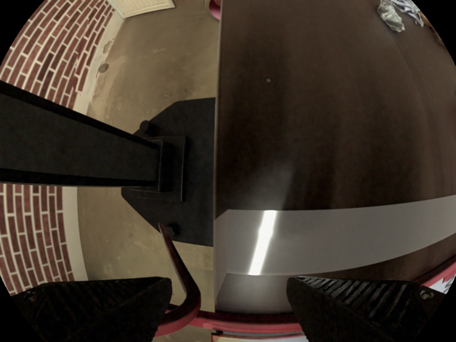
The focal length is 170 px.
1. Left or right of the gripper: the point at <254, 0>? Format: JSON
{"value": "right"}
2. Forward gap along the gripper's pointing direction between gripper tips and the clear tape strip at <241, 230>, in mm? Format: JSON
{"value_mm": 41}
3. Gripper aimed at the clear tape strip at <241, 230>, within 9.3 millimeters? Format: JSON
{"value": false}
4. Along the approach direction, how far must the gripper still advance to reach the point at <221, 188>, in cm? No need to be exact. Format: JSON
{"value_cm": 4}
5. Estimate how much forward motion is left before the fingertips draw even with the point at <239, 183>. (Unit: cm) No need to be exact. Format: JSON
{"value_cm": 4}
